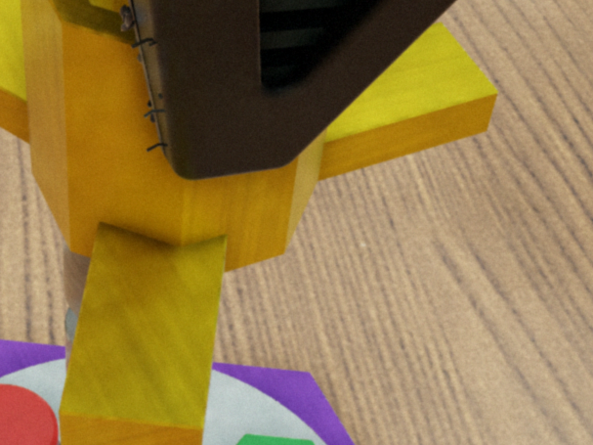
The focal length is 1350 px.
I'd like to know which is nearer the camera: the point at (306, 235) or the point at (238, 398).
When the point at (306, 235) and the point at (238, 398) are compared by distance to the camera, the closer is the point at (238, 398).
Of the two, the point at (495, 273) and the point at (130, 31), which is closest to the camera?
The point at (495, 273) and the point at (130, 31) differ in depth, and the closer of them is the point at (130, 31).
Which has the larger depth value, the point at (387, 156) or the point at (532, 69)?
In terms of distance to the camera, between the point at (387, 156) and the point at (532, 69) the larger belongs to the point at (532, 69).
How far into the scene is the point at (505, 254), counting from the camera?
The photo places the point at (505, 254) at a depth of 16.0 inches.
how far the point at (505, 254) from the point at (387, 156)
Between the point at (505, 254) and the point at (387, 156), the distance is 8.8 inches.
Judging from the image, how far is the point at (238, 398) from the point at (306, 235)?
The segment joining the point at (238, 398) and the point at (306, 235) has a length of 3.6 inches.
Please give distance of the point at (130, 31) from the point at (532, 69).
The direct distance between the point at (130, 31) and the point at (532, 69) works out to 13.3 inches.
